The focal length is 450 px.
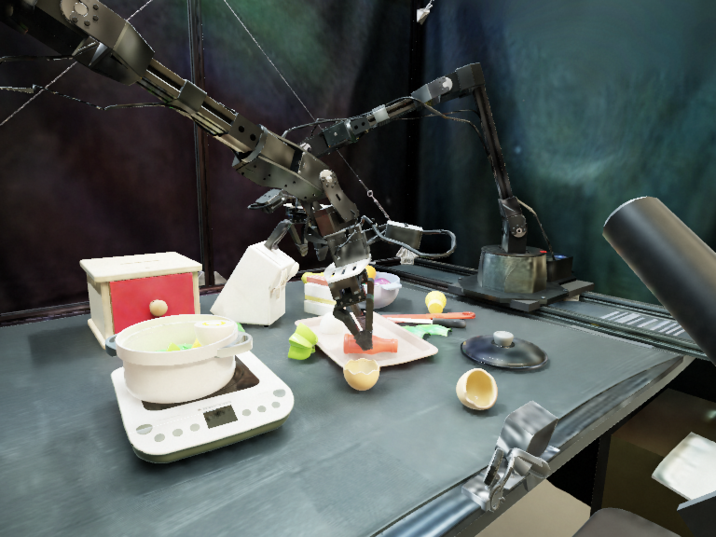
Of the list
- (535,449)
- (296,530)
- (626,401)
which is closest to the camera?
(296,530)

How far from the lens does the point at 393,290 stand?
0.851m

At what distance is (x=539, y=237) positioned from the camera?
108.6 centimetres

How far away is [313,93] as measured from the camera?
3.494ft

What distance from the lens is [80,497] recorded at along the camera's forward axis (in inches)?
13.91

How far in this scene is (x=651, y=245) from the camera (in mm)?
164

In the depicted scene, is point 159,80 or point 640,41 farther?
point 640,41

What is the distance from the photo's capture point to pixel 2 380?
1.799 ft

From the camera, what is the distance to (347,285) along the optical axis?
54.2cm

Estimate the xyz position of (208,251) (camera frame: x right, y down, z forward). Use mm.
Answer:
(-315, -36, 945)

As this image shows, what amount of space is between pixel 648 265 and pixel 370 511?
27.5cm

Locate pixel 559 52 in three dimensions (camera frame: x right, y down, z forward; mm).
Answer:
(430, -460, 958)

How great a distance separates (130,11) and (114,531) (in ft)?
2.753

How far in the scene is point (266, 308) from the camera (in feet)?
2.429

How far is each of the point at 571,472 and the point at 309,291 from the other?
0.794 meters

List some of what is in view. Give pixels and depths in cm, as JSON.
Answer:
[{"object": "white round container", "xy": [161, 368], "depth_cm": 41.3}, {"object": "dark round lid", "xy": [488, 346], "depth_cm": 63.3}]

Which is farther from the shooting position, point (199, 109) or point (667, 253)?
point (199, 109)

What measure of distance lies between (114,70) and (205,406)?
0.332 metres
